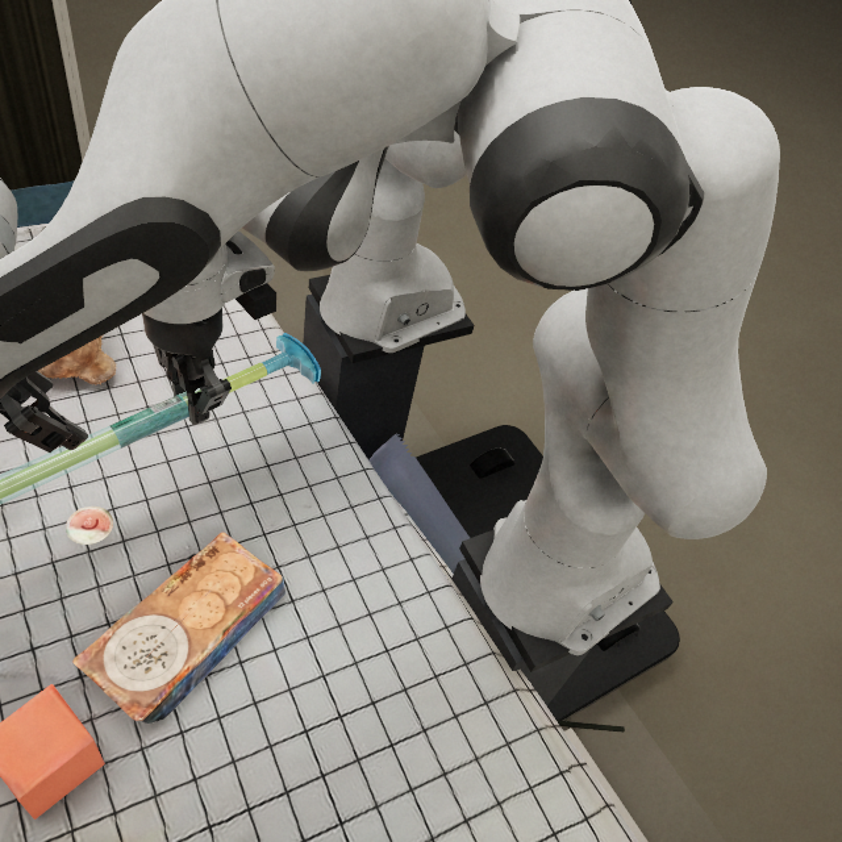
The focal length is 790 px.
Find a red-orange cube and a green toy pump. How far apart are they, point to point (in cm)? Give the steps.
Red-orange cube: at (59, 749), depth ≈ 70.1 cm
Green toy pump: at (132, 424), depth ≈ 82.6 cm
Gap across the image ≈ 28.7 cm
Depth gap = 82.6 - 70.1 = 12.5 cm
Total distance = √(gap across the image² + depth gap²) = √(28.7² + 12.5²) = 31.3 cm
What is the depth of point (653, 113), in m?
0.374
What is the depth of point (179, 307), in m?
0.710
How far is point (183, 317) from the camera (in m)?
0.720
